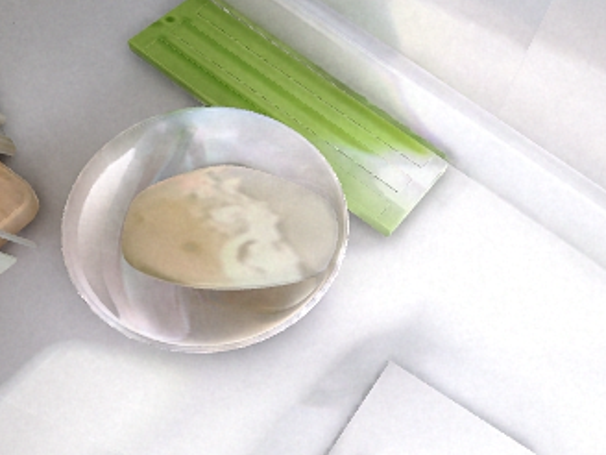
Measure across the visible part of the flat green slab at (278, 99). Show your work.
True span ≈ 24.5 cm
Edges: (164, 16), (419, 201)
Span in the image = √((419 - 164)² + (201 - 16)²) = 315 px
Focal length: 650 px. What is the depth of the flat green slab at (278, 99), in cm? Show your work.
Distance from the camera = focal length × true span / span in the image = 650 × 24.5 / 315 = 50.6 cm
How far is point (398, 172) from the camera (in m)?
0.461
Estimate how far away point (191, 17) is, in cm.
50.8
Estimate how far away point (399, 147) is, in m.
0.472
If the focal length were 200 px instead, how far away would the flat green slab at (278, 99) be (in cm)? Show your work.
Distance from the camera = focal length × true span / span in the image = 200 × 24.5 / 315 = 15.6 cm
